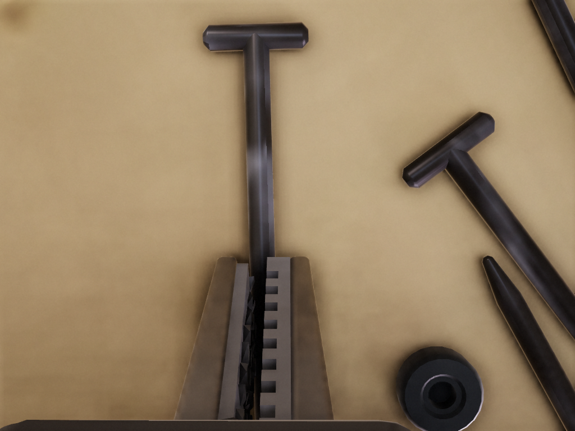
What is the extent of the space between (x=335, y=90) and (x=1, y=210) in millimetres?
69

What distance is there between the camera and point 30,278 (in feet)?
0.38

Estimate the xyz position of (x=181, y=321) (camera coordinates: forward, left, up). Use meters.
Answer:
(0.115, 0.021, -0.021)

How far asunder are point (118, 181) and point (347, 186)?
45mm

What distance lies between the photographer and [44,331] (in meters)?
0.12

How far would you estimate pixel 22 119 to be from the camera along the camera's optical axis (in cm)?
11.5

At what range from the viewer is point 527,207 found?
0.11 m

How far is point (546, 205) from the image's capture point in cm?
11.2

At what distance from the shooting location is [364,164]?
0.370ft

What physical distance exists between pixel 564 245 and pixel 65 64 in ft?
0.34

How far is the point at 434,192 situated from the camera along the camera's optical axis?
0.11m

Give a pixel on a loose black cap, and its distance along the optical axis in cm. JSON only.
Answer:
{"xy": [447, 388], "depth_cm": 11.1}

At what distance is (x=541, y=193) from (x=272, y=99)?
54 millimetres

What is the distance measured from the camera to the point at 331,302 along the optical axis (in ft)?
0.38

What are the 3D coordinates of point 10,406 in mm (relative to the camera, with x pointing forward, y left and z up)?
(117, 55, -38)
